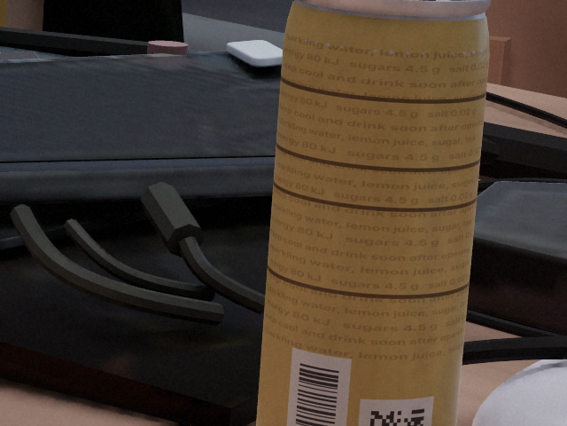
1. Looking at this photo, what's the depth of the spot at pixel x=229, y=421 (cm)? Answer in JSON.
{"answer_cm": 64.4}
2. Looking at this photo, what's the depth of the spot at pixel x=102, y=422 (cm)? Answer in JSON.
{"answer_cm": 65.0}
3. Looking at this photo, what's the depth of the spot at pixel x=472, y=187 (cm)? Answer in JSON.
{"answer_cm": 59.0}
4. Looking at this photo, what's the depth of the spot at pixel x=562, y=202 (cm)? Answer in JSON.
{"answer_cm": 87.8}
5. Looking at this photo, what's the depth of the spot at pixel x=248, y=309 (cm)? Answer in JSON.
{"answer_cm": 69.5}
